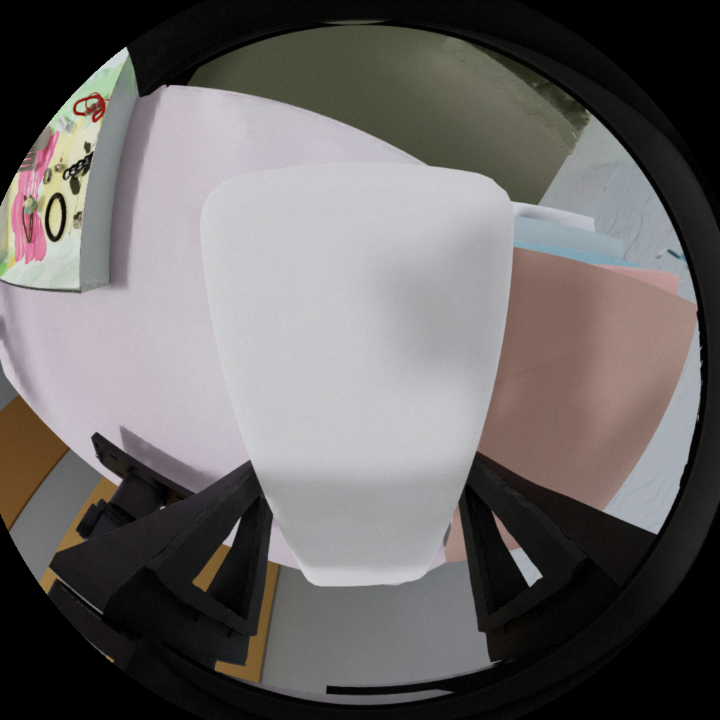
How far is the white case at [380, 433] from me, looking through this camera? About 62 millimetres
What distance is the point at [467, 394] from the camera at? About 58 millimetres
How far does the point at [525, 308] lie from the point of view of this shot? About 83 millimetres
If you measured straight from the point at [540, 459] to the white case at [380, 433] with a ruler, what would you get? About 120 millimetres
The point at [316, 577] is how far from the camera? About 101 millimetres
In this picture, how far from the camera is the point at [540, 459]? About 121 millimetres
